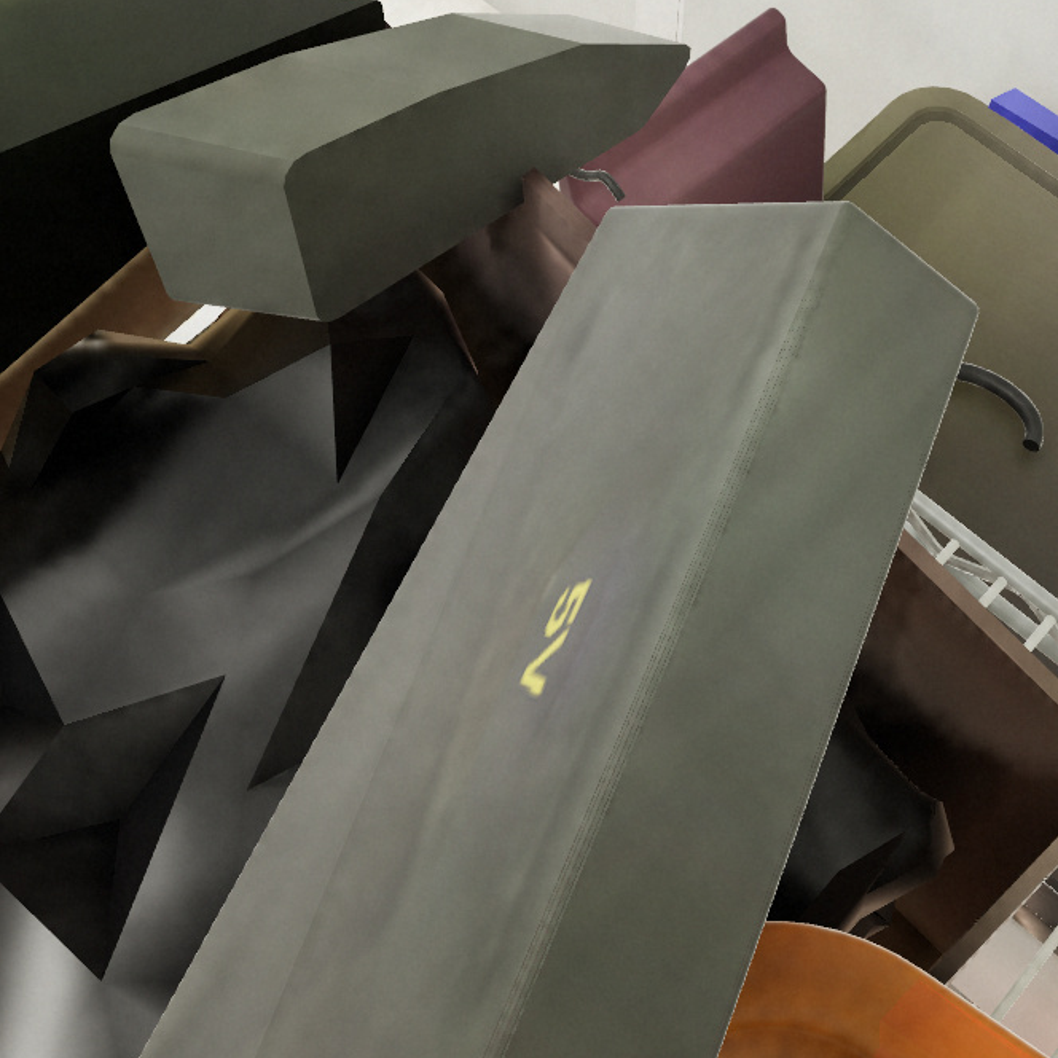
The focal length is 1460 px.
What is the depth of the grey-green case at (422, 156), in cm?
27.9
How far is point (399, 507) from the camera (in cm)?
29.2
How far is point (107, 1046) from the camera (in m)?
0.247
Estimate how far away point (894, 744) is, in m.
0.334
